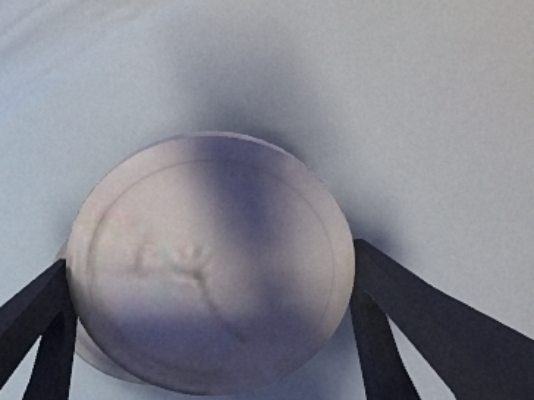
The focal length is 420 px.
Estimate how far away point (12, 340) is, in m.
0.076
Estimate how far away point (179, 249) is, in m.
0.108
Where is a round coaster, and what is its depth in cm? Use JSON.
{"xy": [150, 242], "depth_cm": 10.7}
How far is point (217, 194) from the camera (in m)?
0.104
